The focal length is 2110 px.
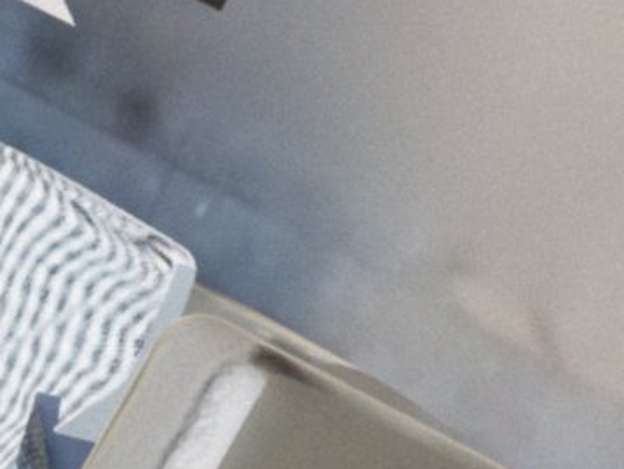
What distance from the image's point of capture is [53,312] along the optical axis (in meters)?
1.631

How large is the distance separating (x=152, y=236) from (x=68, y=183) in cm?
10.6

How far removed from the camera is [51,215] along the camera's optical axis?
1.663 m

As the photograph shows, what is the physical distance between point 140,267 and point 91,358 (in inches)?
3.05

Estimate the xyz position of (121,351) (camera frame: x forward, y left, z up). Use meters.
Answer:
(1.580, 0.143, -0.087)

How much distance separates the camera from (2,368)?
5.415ft

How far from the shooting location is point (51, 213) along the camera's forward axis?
5.460ft

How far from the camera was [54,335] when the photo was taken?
1623 millimetres

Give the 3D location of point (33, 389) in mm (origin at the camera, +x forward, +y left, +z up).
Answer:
(1616, 213, -119)

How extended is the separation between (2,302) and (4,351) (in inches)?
1.58

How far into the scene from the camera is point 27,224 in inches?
65.89

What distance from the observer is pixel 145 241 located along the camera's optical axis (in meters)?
1.602

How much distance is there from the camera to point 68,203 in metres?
1.658

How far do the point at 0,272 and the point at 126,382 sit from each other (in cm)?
17.3

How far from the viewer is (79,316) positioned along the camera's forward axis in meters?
1.615

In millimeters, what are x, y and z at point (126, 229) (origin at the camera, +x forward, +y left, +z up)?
(1617, 142, 4)
